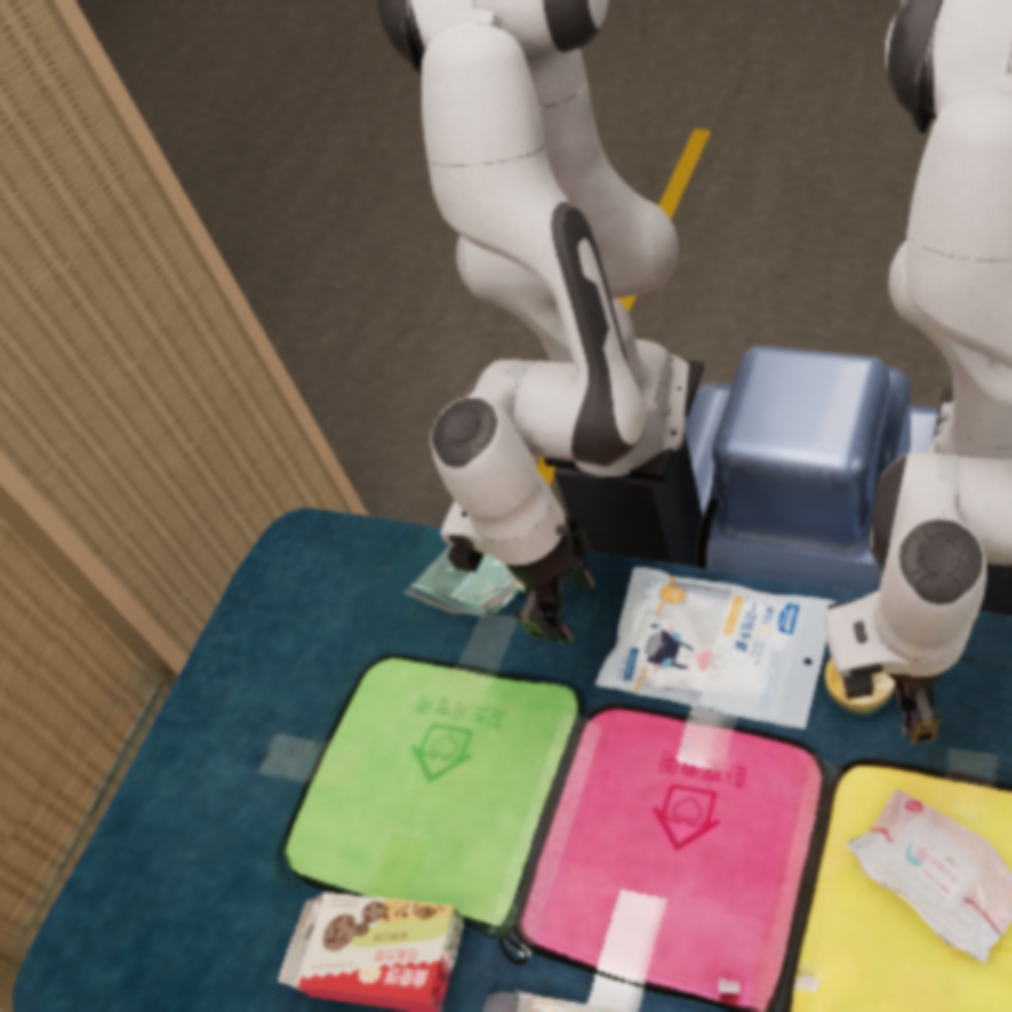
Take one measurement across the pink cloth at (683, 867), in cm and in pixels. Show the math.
Real span: about 28.5 cm
Endpoints: (527, 813), (771, 898)
Span in the image = sqrt((771 - 527)^2 + (898 - 813)^2) = 258 px
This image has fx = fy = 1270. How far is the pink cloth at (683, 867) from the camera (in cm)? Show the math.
Depth = focal length * real span / span in the image = 1270 * 28.5 / 258 = 140.3 cm
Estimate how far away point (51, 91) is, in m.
1.61
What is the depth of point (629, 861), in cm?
136.8
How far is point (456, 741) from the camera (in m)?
1.49
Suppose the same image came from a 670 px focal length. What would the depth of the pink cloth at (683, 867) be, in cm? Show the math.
Depth = focal length * real span / span in the image = 670 * 28.5 / 258 = 74.0 cm
